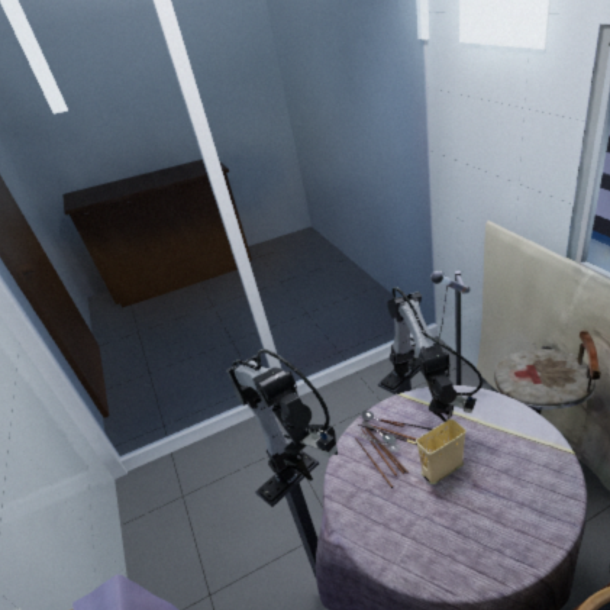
the cream plastic utensil holder located at (441, 449) broader than 0.3 meters -> No
Say the depth of the seat located at (533, 387). (in metres) -> 2.00
what is distance between the cream plastic utensil holder located at (441, 449) and the seat located at (533, 387)
(in metres) -> 0.71
Camera distance of the cream plastic utensil holder located at (441, 449)? (in metres) -> 1.47
